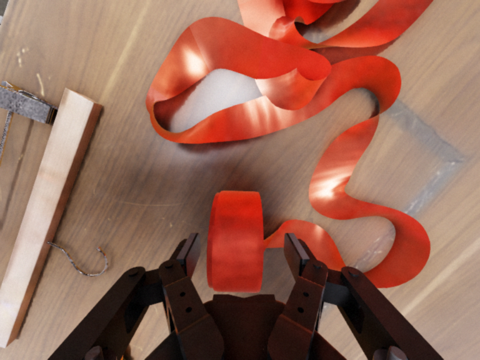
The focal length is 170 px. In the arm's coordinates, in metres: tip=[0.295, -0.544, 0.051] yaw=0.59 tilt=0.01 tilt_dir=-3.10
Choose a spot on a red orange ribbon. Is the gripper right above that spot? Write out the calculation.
Red orange ribbon: at (298, 88)
Spot straight below the gripper: (241, 218)
Error right in the image ≈ 0.051 m
Error up in the image ≈ 0.136 m
Image right, in the arm's axes = (cos(yaw), sin(yaw)) = (cos(0.59), sin(0.59)) = (0.831, 0.556)
Image up, in the arm's axes = (-sin(yaw), cos(yaw)) = (-0.556, 0.831)
Move = error right × image right + error up × image up = 0.051 × (0.831, 0.556) + 0.136 × (-0.556, 0.831) = (-0.033, 0.141) m
Goal = tip + move = (0.295, -0.544) + (-0.033, 0.141) = (0.262, -0.403) m
Distance to move = √((-0.033)² + 0.141²) = 0.145 m
Lined up (within 0.02 m)? 0.145 ≥ 0.02, so no
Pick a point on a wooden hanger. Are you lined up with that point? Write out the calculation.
Wooden hanger: at (32, 235)
Spot straight below the gripper: (241, 218)
Error right in the image ≈ -0.238 m
Error up in the image ≈ -0.015 m
Image right, in the arm's axes = (cos(yaw), sin(yaw)) = (cos(0.59), sin(0.59)) = (0.831, 0.556)
Image up, in the arm's axes = (-sin(yaw), cos(yaw)) = (-0.556, 0.831)
Move = error right × image right + error up × image up = -0.238 × (0.831, 0.556) + (-0.015) × (-0.556, 0.831) = (-0.189, -0.145) m
Goal = tip + move = (0.295, -0.544) + (-0.189, -0.145) = (0.106, -0.689) m
Distance to move = √((-0.189)² + (-0.145)²) = 0.238 m
Lined up (within 0.02 m)? 0.238 ≥ 0.02, so no
